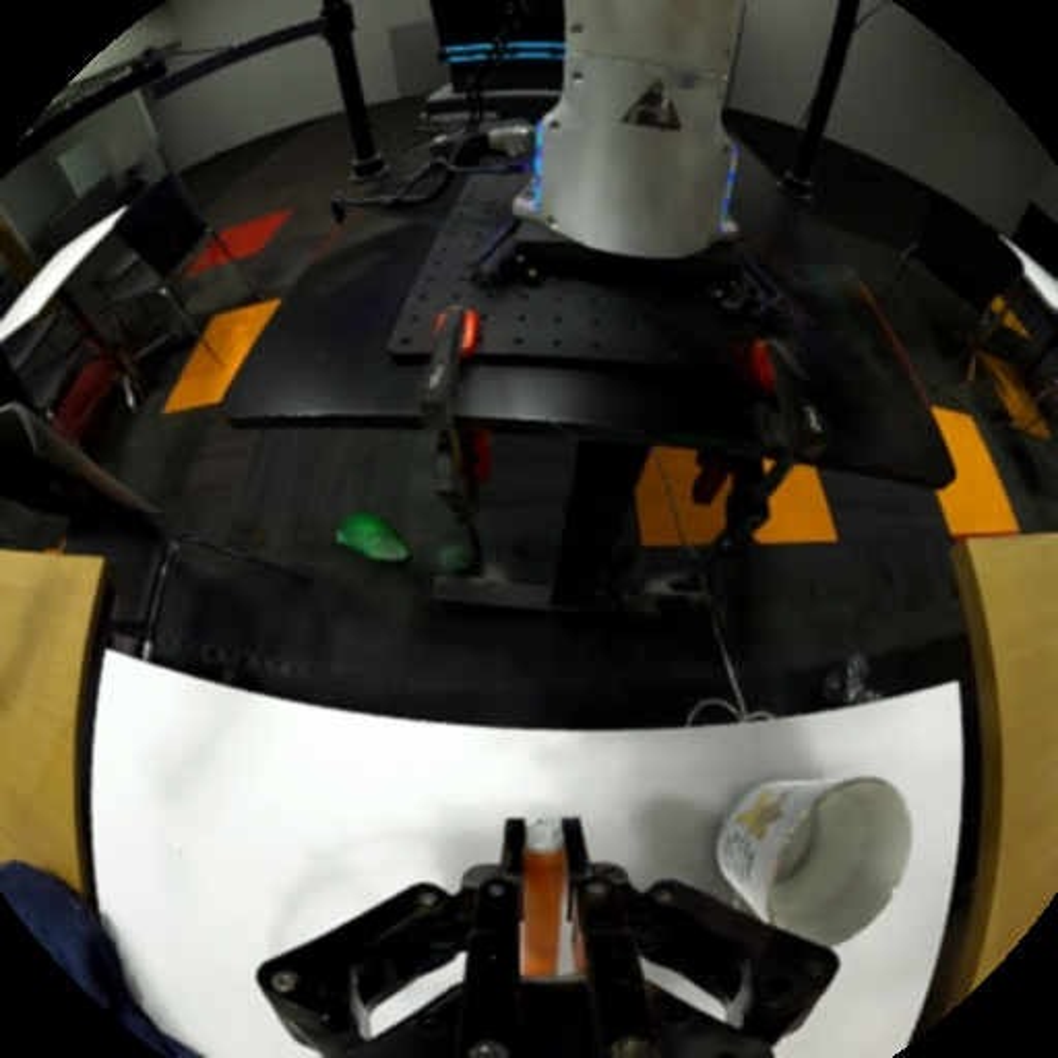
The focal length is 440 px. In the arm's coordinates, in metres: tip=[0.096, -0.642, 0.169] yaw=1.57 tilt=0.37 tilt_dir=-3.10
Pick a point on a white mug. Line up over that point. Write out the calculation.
White mug: pixel (831, 885)
Going straight down, the gripper lands at: (540, 795)
Offset right in the picture ≈ 0.170 m
Offset up in the picture ≈ -0.078 m
Picture right, in the arm's axes = (cos(yaw), sin(yaw)) = (cos(1.57), sin(1.57)) = (0.001, 1.000)
Picture up, in the arm's axes = (-sin(yaw), cos(yaw)) = (-1.000, 0.001)
Move = offset right * picture right + offset up * picture up = 0.170 * (0.001, 1.000) + (-0.078) * (-1.000, 0.001) = (0.078, 0.170) m
Target = tip + move = (0.096, -0.642) + (0.078, 0.170) = (0.174, -0.472) m
Distance to move = sqrt(0.078^2 + 0.170^2) = 0.187 m
Lined up before moving (within 0.02 m)? 0.187 >= 0.02, so no
